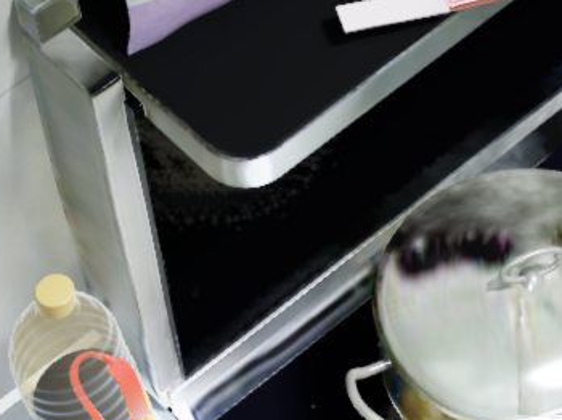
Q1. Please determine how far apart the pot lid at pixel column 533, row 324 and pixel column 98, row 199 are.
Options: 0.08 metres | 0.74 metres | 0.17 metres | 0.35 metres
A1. 0.35 metres

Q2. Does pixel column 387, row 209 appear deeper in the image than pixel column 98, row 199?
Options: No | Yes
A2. Yes

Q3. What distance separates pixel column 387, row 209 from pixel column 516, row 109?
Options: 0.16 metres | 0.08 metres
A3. 0.16 metres

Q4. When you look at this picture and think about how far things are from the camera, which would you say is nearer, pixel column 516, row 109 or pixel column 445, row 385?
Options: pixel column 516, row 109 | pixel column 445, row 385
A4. pixel column 445, row 385

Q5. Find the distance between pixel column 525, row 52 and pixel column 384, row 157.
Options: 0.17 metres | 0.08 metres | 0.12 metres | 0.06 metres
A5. 0.17 metres

